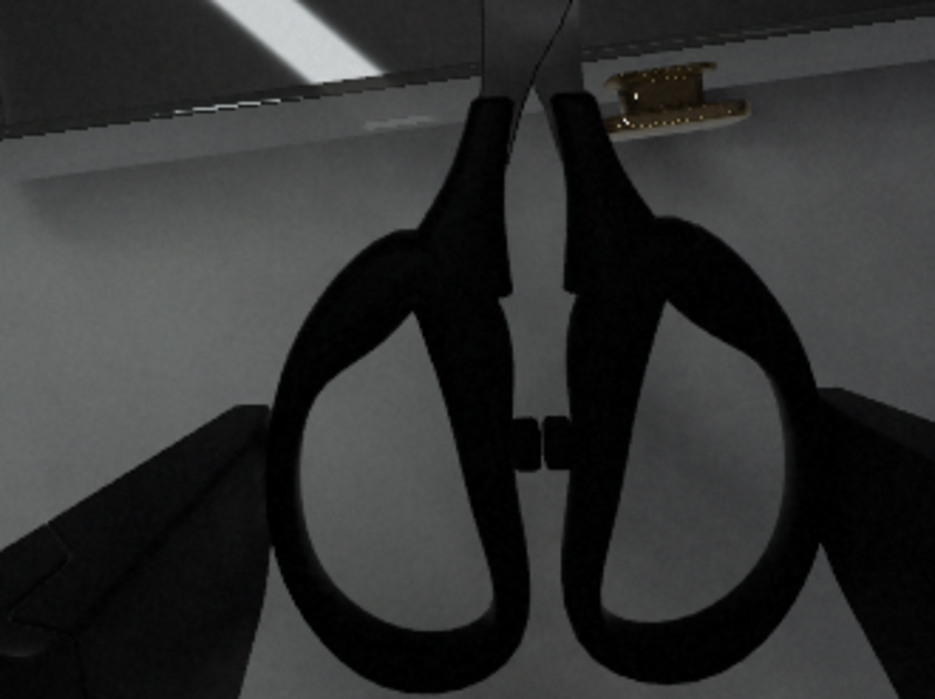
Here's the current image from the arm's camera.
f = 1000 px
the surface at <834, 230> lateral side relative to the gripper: Right
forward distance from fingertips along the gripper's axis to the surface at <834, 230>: 15.4 cm
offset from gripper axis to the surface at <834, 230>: 10.1 cm right, 2.2 cm down
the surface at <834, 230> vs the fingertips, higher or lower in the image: Higher
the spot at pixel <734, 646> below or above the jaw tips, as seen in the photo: Below
